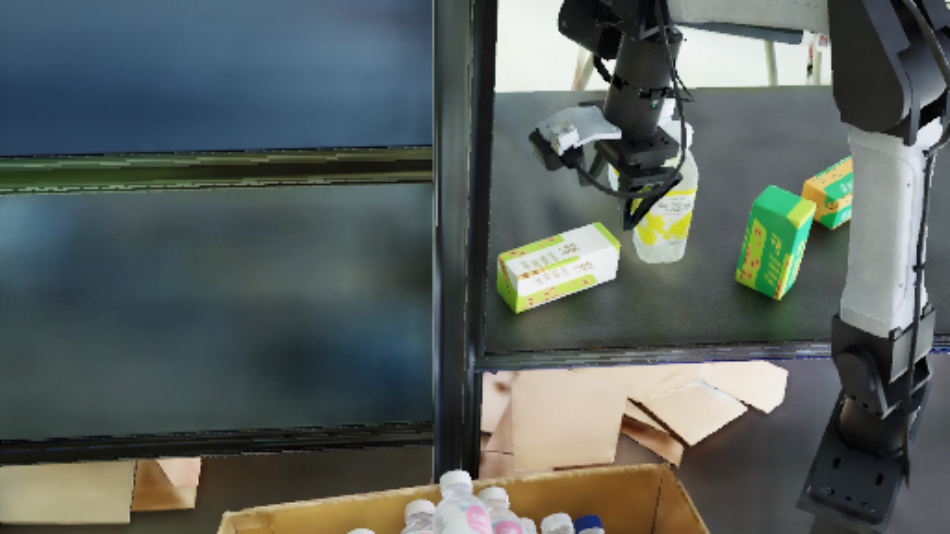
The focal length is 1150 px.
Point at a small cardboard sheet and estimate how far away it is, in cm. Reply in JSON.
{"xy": [147, 494], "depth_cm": 160.6}
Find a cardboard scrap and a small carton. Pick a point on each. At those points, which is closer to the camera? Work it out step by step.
Cardboard scrap: at (548, 419), depth ≈ 171.3 cm
Small carton: at (520, 282), depth ≈ 119.9 cm
Comparison: 119.9 < 171.3
Answer: small carton
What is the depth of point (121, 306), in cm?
137.0
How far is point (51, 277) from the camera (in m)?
1.41
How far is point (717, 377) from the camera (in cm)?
178.4
